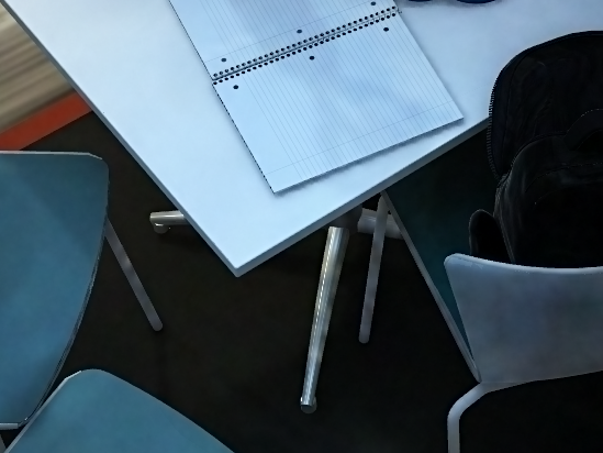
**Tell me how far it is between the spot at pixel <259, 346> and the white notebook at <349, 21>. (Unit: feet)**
Roughly 2.4 feet

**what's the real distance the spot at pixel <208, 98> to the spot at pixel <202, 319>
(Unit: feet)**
Roughly 2.4 feet

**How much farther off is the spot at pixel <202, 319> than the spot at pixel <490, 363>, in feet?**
Roughly 2.3 feet

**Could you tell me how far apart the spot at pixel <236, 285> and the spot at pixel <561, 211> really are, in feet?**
Roughly 3.5 feet

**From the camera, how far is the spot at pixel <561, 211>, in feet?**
Roughly 10.8 feet

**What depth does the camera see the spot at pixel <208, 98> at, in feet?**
Roughly 11.8 feet

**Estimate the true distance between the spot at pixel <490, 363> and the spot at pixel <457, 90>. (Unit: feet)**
Roughly 1.2 feet

